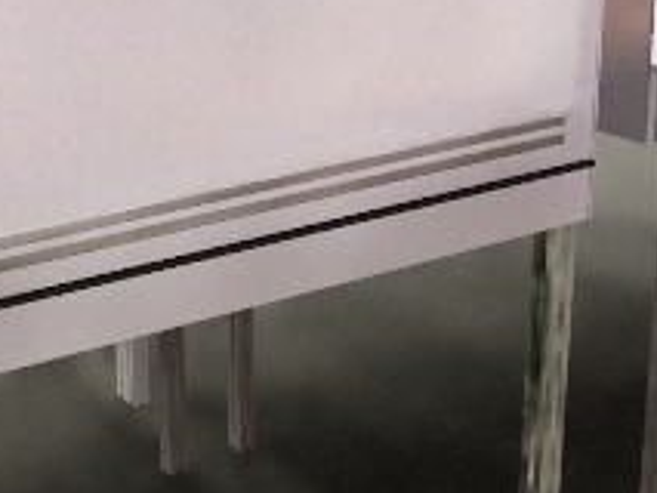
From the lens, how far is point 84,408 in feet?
8.346

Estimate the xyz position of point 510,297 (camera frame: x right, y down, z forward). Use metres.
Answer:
(0.349, 0.097, 3.059)

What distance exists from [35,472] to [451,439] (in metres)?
0.668

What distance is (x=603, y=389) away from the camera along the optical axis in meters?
2.677

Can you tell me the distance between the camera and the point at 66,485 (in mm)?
2297

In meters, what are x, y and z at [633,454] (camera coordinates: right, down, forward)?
(0.463, 0.319, 2.462)

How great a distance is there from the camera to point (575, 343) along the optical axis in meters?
2.856

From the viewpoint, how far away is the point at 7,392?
258.9 centimetres

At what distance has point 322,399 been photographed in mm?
2608

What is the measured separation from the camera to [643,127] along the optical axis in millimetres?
1598

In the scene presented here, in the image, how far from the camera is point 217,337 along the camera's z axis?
283.8cm

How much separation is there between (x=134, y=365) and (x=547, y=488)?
1.024m

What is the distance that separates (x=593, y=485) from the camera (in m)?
2.365

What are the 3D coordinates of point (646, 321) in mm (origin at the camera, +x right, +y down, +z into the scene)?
(583, 137, 2959)
